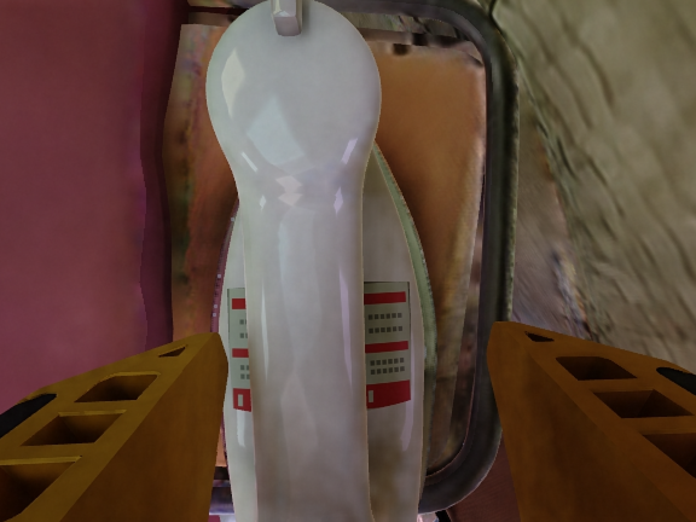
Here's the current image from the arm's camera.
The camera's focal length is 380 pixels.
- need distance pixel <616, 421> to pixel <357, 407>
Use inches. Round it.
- Estimated: 2 inches.
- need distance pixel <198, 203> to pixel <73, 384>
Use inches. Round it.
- Estimated: 6 inches.
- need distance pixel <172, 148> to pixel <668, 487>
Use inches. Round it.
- Estimated: 9 inches.
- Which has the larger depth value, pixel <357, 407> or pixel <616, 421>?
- Pixel <357, 407> is farther.
